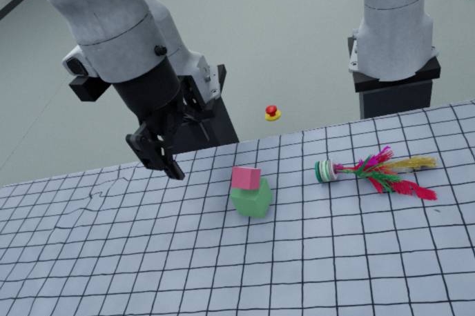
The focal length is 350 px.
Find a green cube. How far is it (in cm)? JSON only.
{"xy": [252, 202], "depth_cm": 58.2}
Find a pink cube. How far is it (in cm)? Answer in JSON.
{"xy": [252, 174], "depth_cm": 55.8}
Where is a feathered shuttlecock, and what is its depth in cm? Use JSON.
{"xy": [377, 175], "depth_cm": 55.3}
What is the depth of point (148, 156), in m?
0.454
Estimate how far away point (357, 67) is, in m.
0.771
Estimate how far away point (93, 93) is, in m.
0.438
